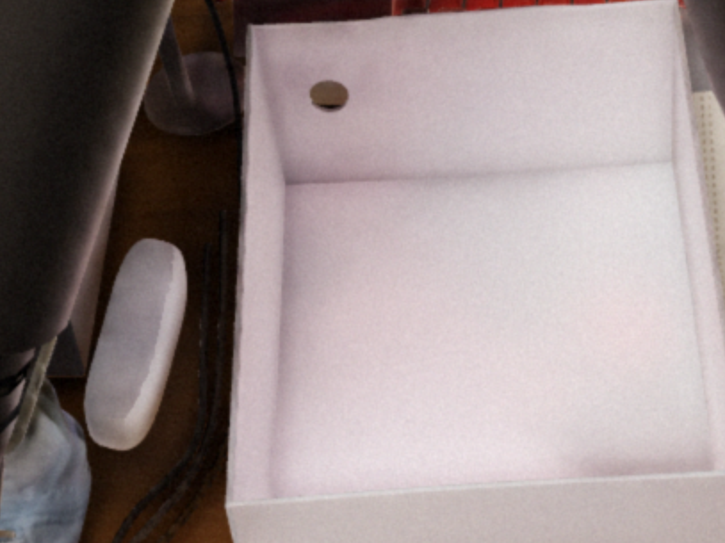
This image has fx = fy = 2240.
Tell me which of the spot at (490, 529) and the spot at (551, 150) sits nearer to the lens.
The spot at (490, 529)
Can you estimate how far the white oblong case at (114, 396) is from the spot at (535, 235), in centimeters?
22 cm
How far back from the lens is the white open shoebox at (439, 307), in centimeters?
104 cm
How much distance separates the camera from the white oblong case at (114, 396), in centimeters?
97 cm
distance camera the spot at (619, 6)
Measure in centimeters.
101 cm
